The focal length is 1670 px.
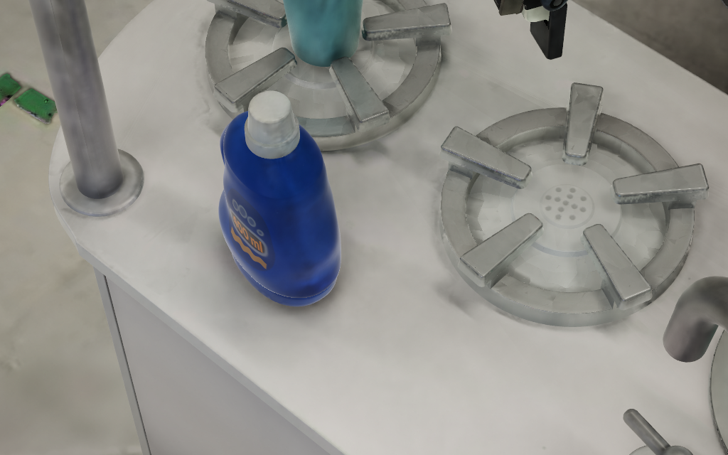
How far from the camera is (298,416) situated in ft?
2.655

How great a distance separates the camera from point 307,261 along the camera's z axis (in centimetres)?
80.3

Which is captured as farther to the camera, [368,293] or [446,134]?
[446,134]

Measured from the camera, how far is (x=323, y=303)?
84.6cm

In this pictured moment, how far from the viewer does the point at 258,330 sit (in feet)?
2.746

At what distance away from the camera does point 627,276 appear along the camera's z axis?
0.821 metres

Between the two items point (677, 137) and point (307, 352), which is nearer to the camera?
point (307, 352)

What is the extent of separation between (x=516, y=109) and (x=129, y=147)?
0.212m

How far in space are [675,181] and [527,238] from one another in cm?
8.4

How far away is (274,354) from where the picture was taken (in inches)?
32.64

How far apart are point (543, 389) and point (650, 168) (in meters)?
0.142

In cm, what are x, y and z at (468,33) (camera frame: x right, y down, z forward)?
(5.9, -11.0, 94.7)

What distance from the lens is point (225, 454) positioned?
0.960 m

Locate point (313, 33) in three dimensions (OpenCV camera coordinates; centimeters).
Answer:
(-2.7, -10.3, 89.1)

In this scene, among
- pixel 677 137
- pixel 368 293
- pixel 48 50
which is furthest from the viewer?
pixel 677 137

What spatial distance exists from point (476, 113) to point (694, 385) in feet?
0.648

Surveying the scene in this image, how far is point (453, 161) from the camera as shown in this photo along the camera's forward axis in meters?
0.871
